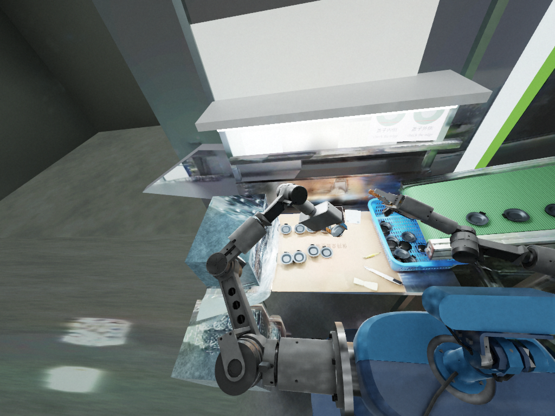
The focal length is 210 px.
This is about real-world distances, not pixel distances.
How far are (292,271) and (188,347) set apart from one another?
0.618 metres

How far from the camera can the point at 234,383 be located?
38.8 cm

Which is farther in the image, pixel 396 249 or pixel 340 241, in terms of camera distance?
pixel 340 241

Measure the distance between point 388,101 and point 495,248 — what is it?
20.56 inches

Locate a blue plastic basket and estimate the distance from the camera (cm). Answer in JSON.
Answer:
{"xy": [450, 264], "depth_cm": 79.9}

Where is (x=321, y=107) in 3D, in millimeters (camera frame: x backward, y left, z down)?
(-675, -145, -330)

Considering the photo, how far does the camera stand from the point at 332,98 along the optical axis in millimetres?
718

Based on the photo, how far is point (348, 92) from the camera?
2.418 feet

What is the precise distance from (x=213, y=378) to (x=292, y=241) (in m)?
0.701

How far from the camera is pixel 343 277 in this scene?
940mm

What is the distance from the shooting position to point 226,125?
0.724 meters

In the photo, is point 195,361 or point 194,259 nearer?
point 194,259

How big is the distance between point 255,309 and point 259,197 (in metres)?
0.579

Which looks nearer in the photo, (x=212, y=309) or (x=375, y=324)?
(x=375, y=324)

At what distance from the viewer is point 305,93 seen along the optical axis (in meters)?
0.789

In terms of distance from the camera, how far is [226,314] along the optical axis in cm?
106.8

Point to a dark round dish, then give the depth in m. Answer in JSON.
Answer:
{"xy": [508, 214], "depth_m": 0.752}

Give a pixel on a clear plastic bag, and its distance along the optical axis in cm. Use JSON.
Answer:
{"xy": [252, 296], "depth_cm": 93.0}

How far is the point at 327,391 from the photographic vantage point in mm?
400

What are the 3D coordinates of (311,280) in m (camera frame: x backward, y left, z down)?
(-0.948, -0.156, 0.336)
